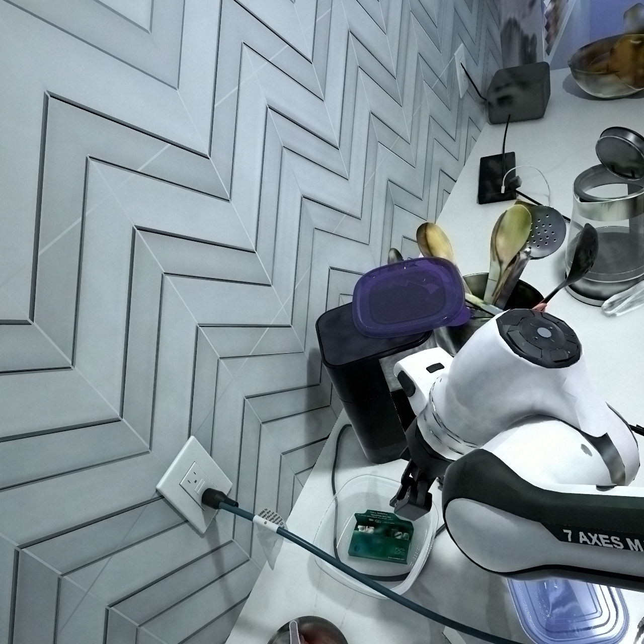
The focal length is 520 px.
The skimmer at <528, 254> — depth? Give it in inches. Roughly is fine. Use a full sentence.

Along the camera's viewing axis, the skimmer at <528, 254> is 34 inches out.

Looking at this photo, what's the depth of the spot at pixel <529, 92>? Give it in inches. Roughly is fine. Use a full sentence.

From where the picture was taken, the spot at pixel <529, 92> is about 61 inches away.

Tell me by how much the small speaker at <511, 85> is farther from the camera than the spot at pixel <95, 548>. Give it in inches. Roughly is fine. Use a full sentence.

The depth offset of the small speaker at <511, 85> relative to the spot at pixel <95, 548> is 40 inches.

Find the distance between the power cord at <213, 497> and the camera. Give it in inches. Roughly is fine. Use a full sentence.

Relative to the camera, the power cord at <213, 497> sits at a depth of 26 inches.

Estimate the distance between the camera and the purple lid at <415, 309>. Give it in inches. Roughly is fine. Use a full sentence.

The picture puts the purple lid at <415, 309> at a depth of 31 inches.

